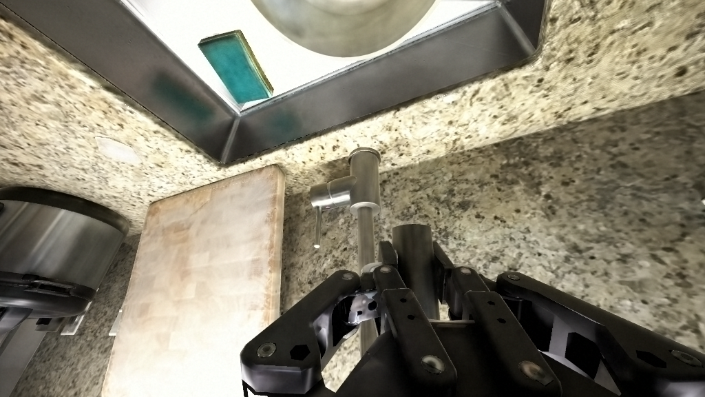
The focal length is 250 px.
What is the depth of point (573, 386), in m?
0.065
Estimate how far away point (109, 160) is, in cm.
45.1
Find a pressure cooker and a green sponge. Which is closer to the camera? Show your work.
Pressure cooker: pixel (43, 225), depth ~ 50.4 cm
Green sponge: pixel (223, 54), depth ~ 42.6 cm
Compare the depths: 42.6 < 50.4
Closer: green sponge
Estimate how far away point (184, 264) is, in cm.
46.3
